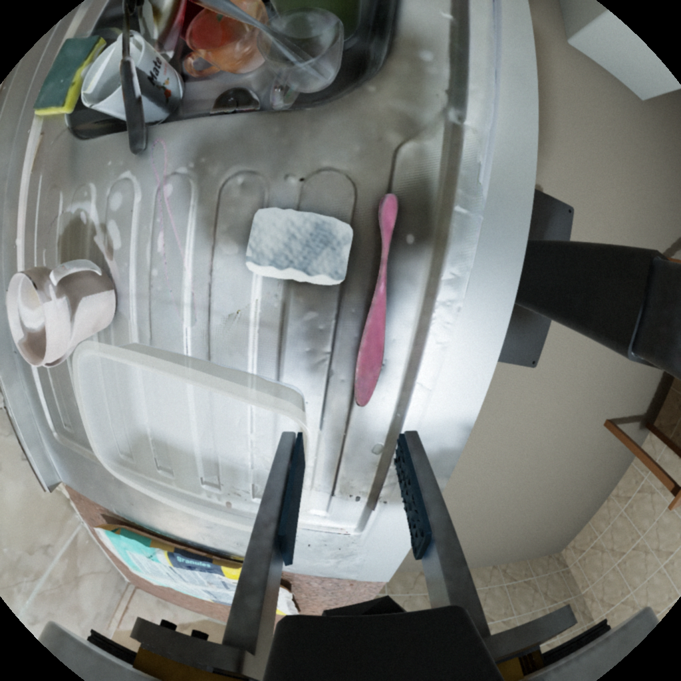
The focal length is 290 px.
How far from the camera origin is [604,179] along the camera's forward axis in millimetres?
844

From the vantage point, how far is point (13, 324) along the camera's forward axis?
14.2 centimetres

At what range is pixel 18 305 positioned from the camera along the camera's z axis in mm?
147

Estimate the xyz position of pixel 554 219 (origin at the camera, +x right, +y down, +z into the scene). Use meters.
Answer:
(0.675, -0.383, 0.699)

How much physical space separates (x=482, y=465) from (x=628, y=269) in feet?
4.60

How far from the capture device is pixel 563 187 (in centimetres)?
89.1

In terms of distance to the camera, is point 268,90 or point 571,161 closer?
point 268,90

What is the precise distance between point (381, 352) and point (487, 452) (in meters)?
1.43

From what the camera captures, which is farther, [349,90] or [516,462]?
[516,462]

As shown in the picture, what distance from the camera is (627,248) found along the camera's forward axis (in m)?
0.23

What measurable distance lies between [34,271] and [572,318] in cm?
61.8

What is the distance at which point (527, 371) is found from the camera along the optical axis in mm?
1165

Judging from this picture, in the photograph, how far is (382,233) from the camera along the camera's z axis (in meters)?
0.20

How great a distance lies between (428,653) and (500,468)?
1.74 meters

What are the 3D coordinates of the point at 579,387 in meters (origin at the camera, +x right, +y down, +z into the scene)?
(1.270, 0.249, 1.184)

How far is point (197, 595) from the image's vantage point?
15.37 inches

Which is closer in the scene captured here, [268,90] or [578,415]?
[268,90]
